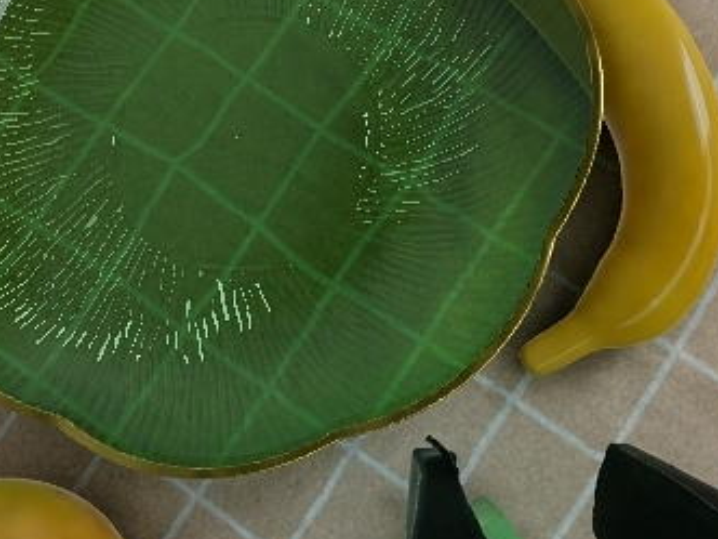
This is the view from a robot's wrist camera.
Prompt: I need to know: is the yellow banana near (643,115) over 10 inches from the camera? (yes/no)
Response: No

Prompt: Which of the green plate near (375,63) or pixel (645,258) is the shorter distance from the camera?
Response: Pixel (645,258)

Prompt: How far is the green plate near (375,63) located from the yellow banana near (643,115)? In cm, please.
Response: 9.9 centimeters

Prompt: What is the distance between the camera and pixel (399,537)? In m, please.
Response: 0.204 meters

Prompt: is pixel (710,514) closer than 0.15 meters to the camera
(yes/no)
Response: Yes

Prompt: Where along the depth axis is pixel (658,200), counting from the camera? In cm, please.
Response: 19.3 centimeters

